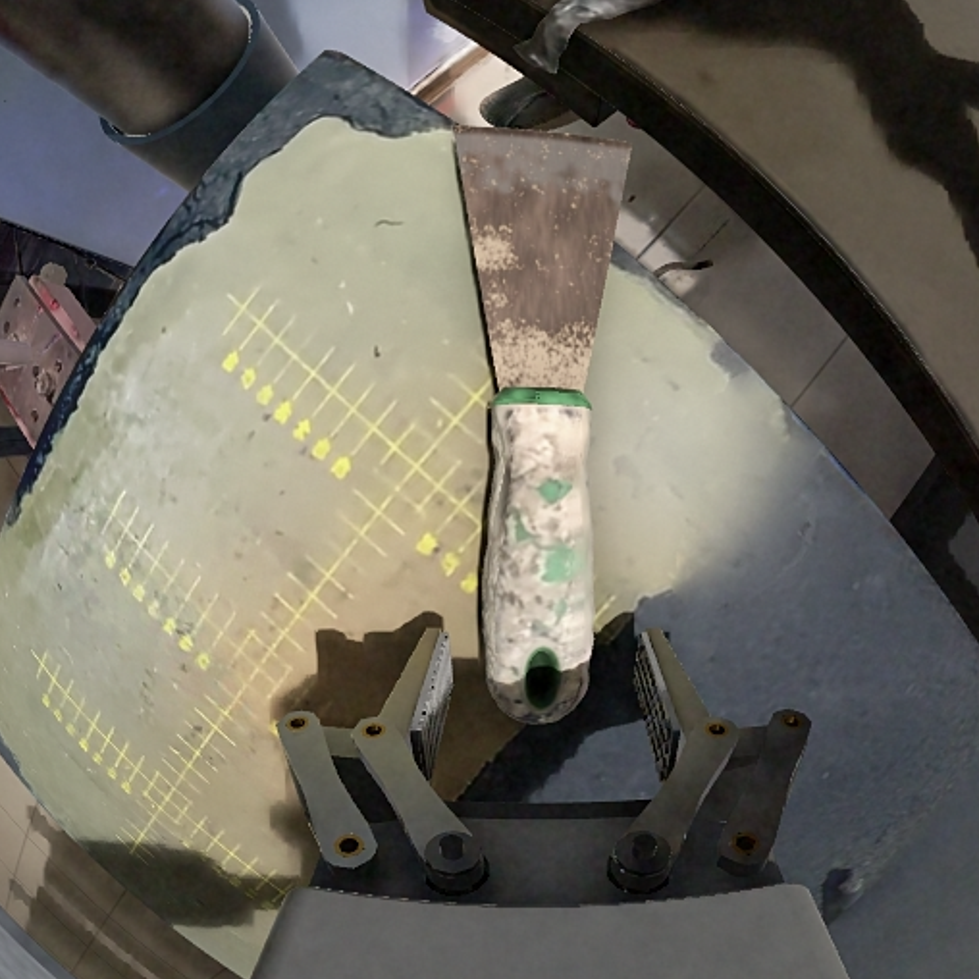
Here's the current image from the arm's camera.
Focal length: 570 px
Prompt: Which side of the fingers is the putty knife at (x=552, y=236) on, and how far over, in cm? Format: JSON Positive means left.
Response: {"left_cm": -0.3}

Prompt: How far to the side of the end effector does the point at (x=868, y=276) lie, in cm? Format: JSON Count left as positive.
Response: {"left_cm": -11.2}

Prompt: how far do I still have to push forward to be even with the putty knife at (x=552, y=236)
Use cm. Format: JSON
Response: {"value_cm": 3.6}

